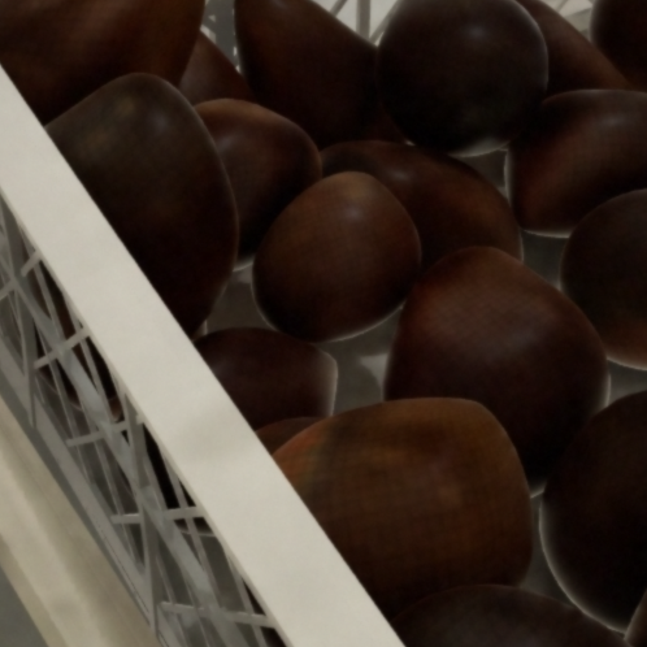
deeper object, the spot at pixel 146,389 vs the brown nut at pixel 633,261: brown nut at pixel 633,261
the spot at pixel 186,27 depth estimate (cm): 41.6
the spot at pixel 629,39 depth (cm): 49.5
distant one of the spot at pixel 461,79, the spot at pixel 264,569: spot at pixel 461,79
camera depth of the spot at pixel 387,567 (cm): 28.5
